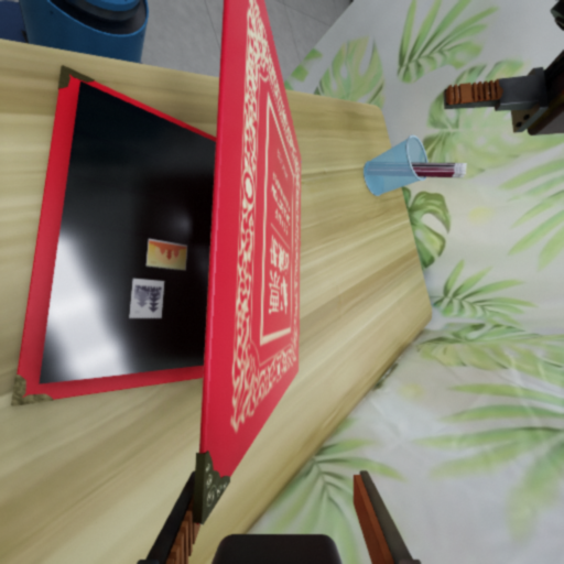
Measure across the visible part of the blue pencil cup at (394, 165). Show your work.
Physical size ≈ 7.9 cm
Opposite edges: (389, 150), (402, 186)
Size in pixels = √((402 − 389)² + (186 − 150)²) = 38 px
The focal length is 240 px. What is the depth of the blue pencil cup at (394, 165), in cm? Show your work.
Depth = focal length × physical size ÷ size in pixels = 240 × 7.9 ÷ 38 = 49.9 cm
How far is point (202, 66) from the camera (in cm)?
114.9
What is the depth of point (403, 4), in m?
0.568
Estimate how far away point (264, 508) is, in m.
0.341
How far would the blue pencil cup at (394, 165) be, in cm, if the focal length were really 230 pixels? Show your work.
Depth = focal length × physical size ÷ size in pixels = 230 × 7.9 ÷ 38 = 47.8 cm
